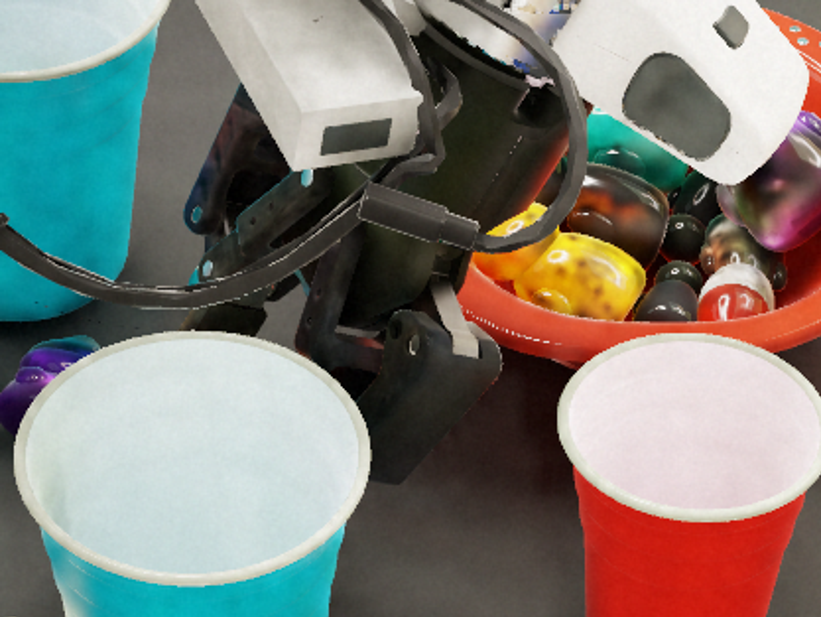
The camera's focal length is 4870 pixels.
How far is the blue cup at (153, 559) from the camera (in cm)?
133.3
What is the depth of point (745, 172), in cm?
135.8
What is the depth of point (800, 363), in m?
1.54
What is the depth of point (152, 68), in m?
1.62
